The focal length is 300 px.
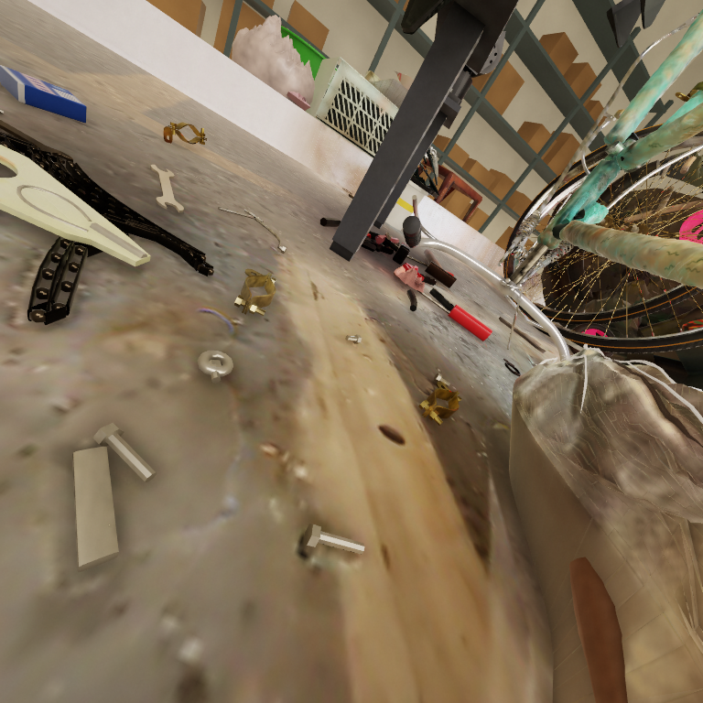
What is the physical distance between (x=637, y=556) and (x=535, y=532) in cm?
7.6

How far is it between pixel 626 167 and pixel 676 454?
62.4cm

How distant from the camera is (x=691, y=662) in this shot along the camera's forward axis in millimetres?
89

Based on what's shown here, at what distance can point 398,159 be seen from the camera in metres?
0.40

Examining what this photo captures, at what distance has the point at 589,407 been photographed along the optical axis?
0.698 ft

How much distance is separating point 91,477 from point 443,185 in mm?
1649

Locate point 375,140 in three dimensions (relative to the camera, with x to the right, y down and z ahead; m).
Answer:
(0.094, -0.817, 1.145)

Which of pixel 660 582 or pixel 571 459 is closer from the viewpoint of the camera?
pixel 660 582

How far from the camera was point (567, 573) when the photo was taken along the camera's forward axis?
16.1 cm

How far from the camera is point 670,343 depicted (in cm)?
76.6

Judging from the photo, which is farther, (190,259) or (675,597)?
(190,259)

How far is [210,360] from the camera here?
0.17 m

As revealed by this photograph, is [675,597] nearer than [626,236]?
Yes

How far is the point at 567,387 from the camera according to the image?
0.771ft

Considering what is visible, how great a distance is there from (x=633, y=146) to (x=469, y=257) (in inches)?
12.11

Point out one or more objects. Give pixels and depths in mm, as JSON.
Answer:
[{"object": "cream hexagonal plate", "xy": [47, 192], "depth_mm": 199}, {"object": "white plastic crate", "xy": [375, 95], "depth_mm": 1051}, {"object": "bicycle wheel", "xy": [644, 342], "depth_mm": 802}, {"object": "small blue box", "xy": [24, 87], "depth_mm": 297}, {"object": "open-ended wrench", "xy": [167, 190], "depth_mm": 317}, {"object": "small metal strip", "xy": [98, 526], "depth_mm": 97}]

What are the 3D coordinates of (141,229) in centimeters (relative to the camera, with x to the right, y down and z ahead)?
(-16.5, -9.6, 23.2)

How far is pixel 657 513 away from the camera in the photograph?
133mm
